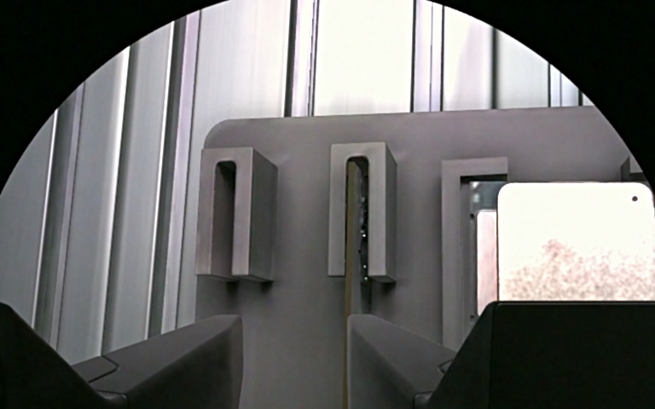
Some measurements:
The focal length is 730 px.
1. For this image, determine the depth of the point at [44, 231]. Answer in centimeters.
That's 24.0 cm.
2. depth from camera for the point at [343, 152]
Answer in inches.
7.5 in or so.
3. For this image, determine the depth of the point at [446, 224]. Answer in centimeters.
19.2 cm or so.
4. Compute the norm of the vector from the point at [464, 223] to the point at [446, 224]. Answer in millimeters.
Around 6 mm.
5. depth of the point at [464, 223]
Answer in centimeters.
The point at [464, 223] sits about 19.5 cm away.
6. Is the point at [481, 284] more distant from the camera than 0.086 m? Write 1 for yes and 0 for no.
1
